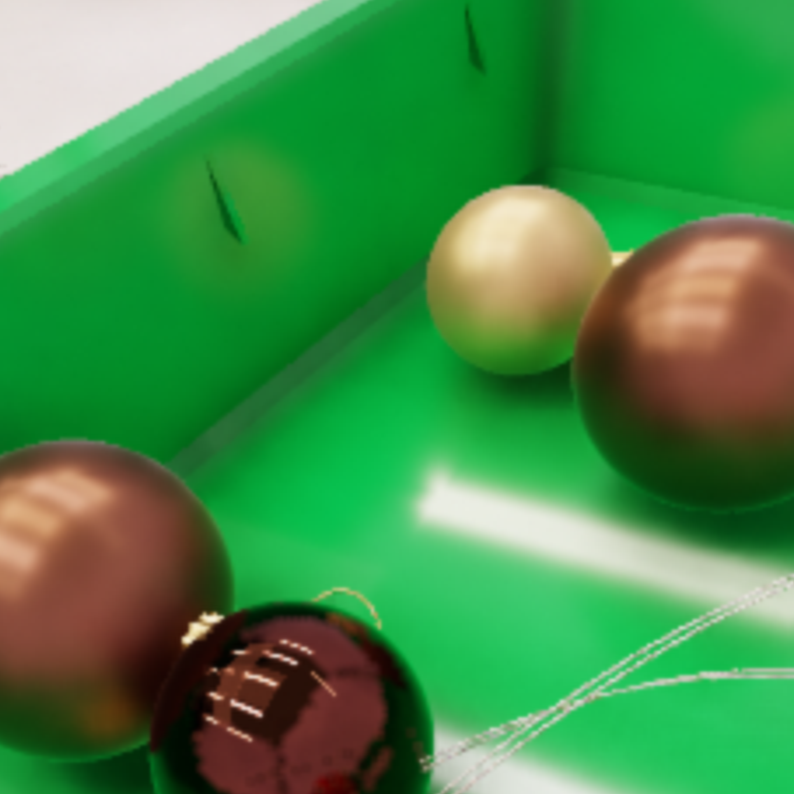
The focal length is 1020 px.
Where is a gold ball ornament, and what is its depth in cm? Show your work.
Location: (508, 246)
Endpoints: (469, 362), (562, 192)
Span in pixels = sqrt((562 - 469)^2 + (362 - 192)^2) = 194 px
True span: about 3.0 cm
Depth = focal length * true span / span in pixels = 1020 * 3.0 / 194 = 15.8 cm
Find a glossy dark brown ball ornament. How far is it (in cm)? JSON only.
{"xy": [236, 711], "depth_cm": 10.0}
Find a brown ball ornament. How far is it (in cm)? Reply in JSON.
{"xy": [708, 379], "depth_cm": 12.3}
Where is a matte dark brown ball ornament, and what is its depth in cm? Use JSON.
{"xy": [40, 543], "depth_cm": 11.0}
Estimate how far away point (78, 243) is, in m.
0.146
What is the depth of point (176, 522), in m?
0.118
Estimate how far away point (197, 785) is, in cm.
10.1
